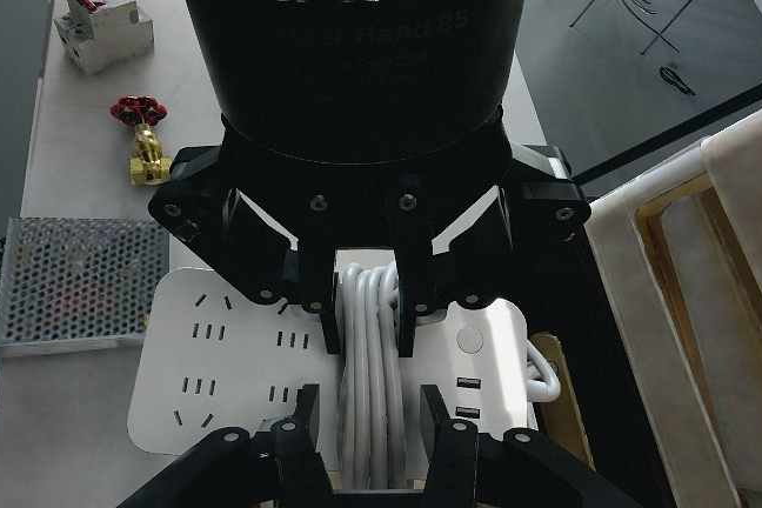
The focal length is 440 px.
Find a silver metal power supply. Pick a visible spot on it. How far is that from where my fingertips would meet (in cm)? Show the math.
Where the fingertips would meet: at (371, 403), depth: about 19.3 cm
Silver metal power supply: at (86, 295), depth: about 31.2 cm
Forward = object depth - fingertip depth = 31.2 - 19.3 = 11.9 cm
Right of the fingertips: about -20.1 cm
Down from the fingertips: about -3.6 cm
Straight-line distance = sqrt(forward^2 + right^2 + down^2) = sqrt(11.9^2 + (-20.1)^2 + (-3.6)^2) = 23.6 cm
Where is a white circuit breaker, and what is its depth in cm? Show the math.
Pixel: (91, 37)
Opposite edges: (62, 44), (143, 10)
Apparent span = sqrt((143 - 62)^2 + (44 - 10)^2) = 88 px
True span: about 8.0 cm
Depth = focal length * true span / apparent span = 440 * 8.0 / 88 = 40.0 cm
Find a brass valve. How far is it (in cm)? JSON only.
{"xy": [156, 167], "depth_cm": 38.6}
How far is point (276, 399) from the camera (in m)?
0.206
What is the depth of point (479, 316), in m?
0.218
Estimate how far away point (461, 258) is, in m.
0.165
